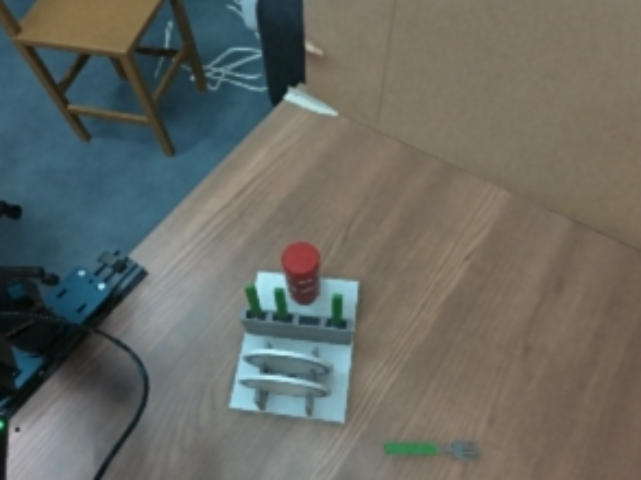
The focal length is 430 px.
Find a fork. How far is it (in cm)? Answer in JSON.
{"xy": [393, 450], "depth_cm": 52.1}
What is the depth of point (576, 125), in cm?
54.4
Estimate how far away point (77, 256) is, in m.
1.55
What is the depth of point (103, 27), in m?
1.38
